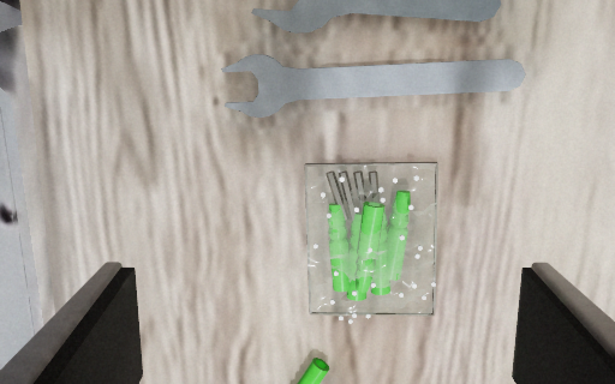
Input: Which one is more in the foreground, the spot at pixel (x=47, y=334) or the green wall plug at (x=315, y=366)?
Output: The spot at pixel (x=47, y=334).
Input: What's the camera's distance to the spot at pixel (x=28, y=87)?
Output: 202 millimetres.
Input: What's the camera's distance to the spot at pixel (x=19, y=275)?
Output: 206 millimetres.
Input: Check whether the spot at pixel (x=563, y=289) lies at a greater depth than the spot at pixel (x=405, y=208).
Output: No.
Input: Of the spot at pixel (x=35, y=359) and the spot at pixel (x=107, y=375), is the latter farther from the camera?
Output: Yes.
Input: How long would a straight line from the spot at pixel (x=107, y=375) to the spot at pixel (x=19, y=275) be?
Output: 97 millimetres.
